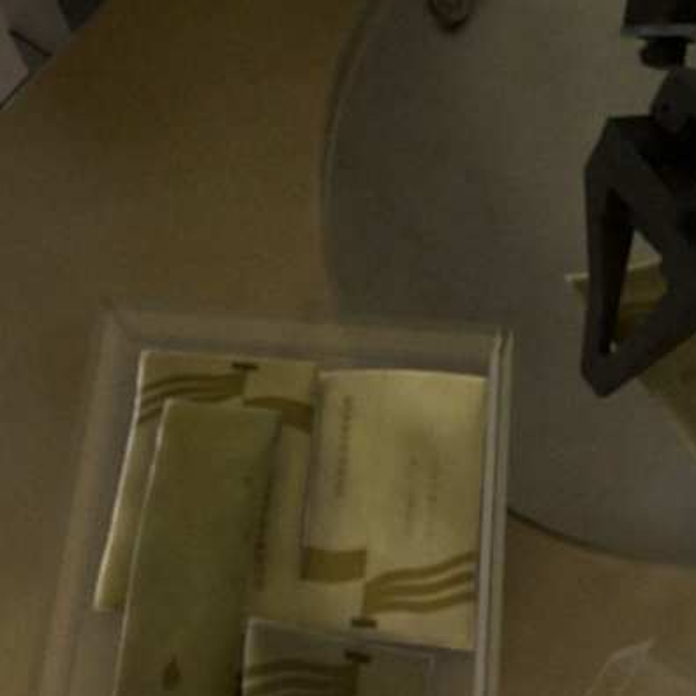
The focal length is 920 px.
* **d(the striped cream sachet at (409, 545), the spot at pixel (626, 88)) (inches):** 14
* **d(the spot at pixel (437, 217), the long striped packet at (184, 536)) (inches):** 10
* **d(the spot at pixel (39, 9), the spot at pixel (460, 164)) (inches):** 12
* **d(the spot at pixel (689, 55), the spot at pixel (414, 570)) (inches):** 16
* **shallower of the spot at pixel (460, 164) and the striped cream sachet at (409, 545):** striped cream sachet at (409, 545)
* **depth of the long striped packet at (184, 536) (inches):** 12
* **estimated depth of the spot at pixel (437, 217) (inches):** 20
